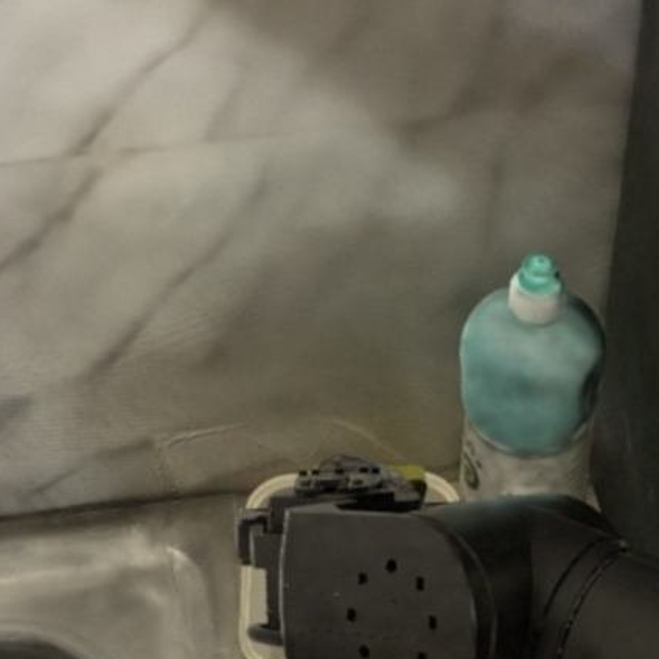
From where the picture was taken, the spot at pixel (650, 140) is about 80.0 centimeters away.
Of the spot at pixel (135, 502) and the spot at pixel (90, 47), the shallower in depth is the spot at pixel (90, 47).
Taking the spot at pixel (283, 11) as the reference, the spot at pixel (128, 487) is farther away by 25.1 centimeters.
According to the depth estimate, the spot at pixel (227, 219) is 85.7 centimeters from the camera.
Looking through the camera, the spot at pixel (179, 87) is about 78.8 centimeters away.
